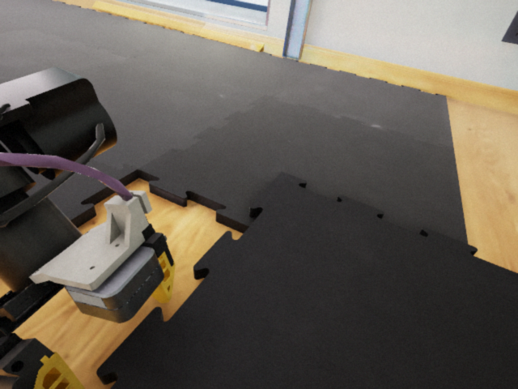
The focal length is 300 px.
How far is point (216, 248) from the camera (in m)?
0.34
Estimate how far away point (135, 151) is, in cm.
51.1
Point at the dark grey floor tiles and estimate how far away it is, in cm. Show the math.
Position in the image: (371, 107)
Endpoints: (297, 80), (449, 123)
Apparent span = sqrt((449 - 297)^2 + (123 - 80)^2) = 158 px
True span: about 46.7 cm
Depth = focal length * true span / apparent span = 300 * 46.7 / 158 = 88.7 cm
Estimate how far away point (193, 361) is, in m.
0.25
